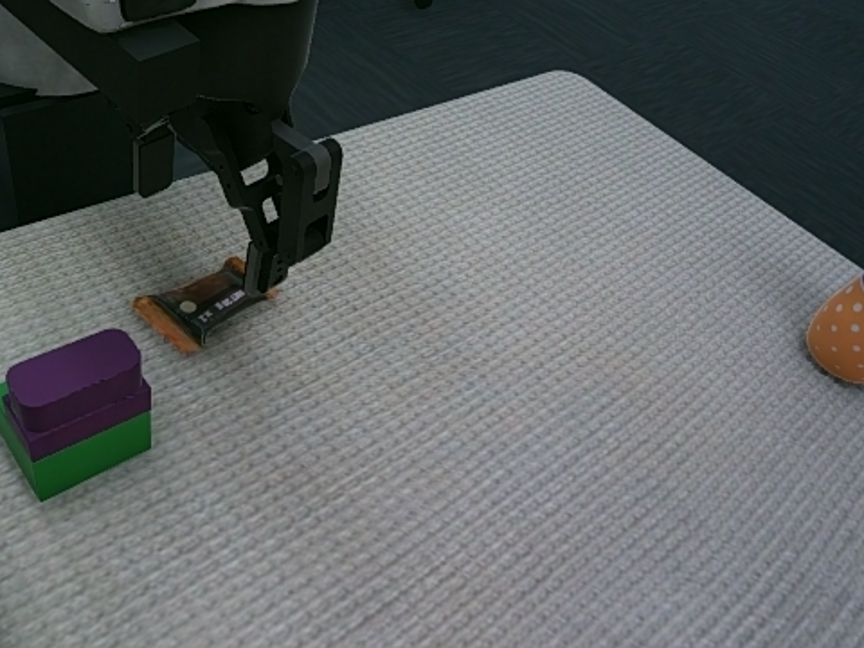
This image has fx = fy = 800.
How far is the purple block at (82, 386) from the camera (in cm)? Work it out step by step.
Physical size: about 7.0 cm
Edges: (7, 421), (142, 360)
Size in pixels = sqrt((142 - 7)^2 + (421 - 360)^2) = 148 px
Depth = focal length * physical size / size in pixels = 800 * 7.0 / 148 = 37.8 cm
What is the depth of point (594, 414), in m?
0.522
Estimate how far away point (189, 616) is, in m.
0.385
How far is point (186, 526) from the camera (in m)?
0.416
